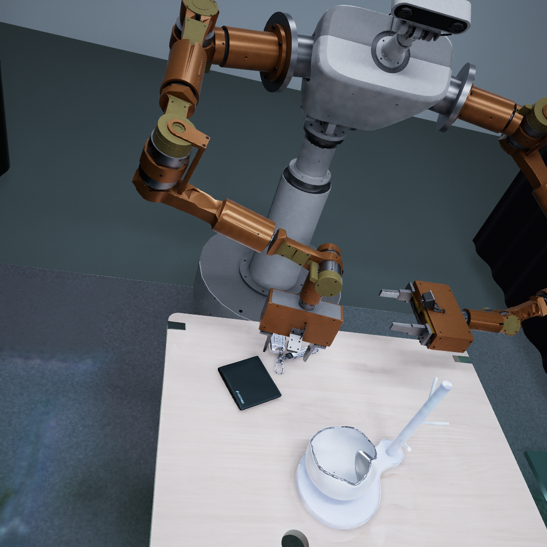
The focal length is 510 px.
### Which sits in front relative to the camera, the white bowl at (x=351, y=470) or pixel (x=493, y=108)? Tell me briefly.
the white bowl at (x=351, y=470)

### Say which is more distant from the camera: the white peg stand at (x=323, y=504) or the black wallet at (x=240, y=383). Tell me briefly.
The black wallet is farther.

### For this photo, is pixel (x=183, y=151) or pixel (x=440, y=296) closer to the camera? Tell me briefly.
Should be pixel (x=183, y=151).

